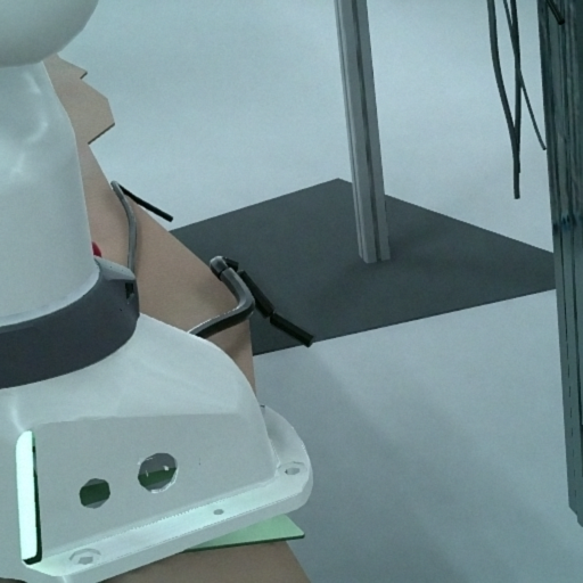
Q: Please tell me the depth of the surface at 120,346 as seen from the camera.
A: 3.8 feet
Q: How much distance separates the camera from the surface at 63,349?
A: 3.7 feet
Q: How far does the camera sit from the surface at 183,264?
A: 5.0 feet
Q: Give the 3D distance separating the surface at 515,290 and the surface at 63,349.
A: 7.0 feet
